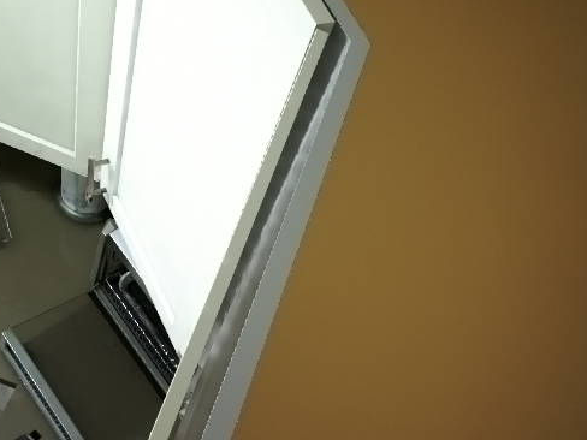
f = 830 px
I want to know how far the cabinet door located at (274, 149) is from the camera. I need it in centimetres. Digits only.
64.9
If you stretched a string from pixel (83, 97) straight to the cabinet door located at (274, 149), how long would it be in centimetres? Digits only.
85.5
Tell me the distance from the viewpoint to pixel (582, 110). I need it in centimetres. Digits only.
75.7
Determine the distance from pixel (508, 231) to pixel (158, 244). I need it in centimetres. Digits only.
85.6
